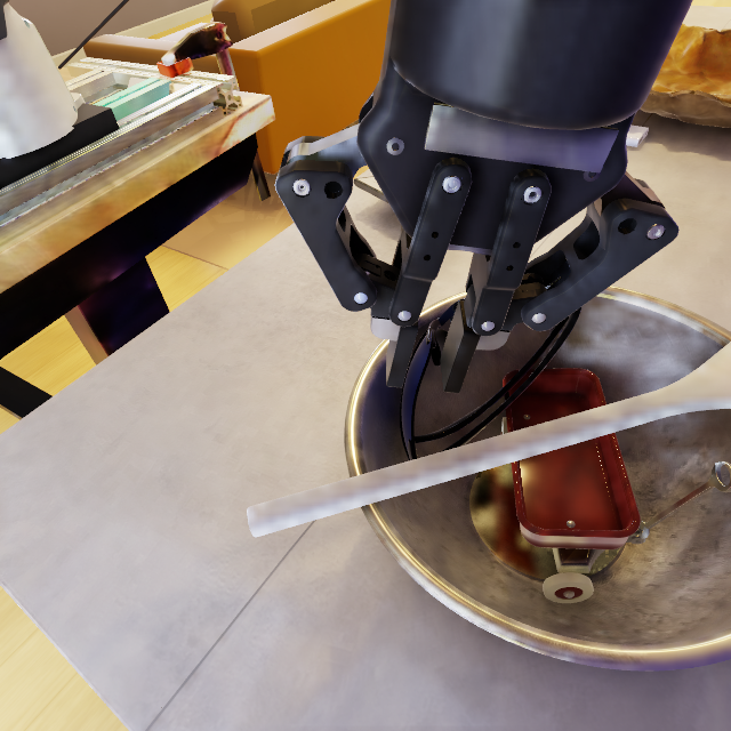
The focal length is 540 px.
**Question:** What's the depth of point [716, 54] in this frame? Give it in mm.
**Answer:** 641

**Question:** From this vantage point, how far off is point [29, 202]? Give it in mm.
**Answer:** 519

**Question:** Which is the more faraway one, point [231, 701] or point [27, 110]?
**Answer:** point [27, 110]

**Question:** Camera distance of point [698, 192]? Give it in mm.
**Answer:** 493

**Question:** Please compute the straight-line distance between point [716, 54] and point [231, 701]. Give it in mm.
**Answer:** 809

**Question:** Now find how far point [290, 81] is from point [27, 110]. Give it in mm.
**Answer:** 1474

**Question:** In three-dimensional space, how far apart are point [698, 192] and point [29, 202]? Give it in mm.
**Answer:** 626

